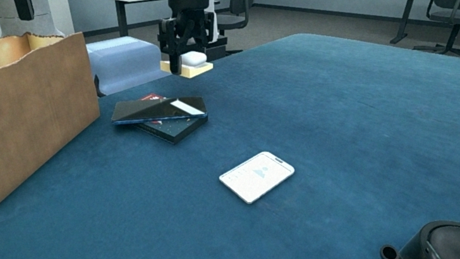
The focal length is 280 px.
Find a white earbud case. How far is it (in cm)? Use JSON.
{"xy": [188, 58], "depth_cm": 53.2}
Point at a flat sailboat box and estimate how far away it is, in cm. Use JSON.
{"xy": [155, 128], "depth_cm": 45.2}
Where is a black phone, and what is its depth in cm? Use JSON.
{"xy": [162, 109], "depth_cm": 49.4}
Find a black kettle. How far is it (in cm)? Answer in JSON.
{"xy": [415, 258], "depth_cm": 22.2}
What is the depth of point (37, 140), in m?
0.385
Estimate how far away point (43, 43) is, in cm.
49.5
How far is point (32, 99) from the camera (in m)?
0.368
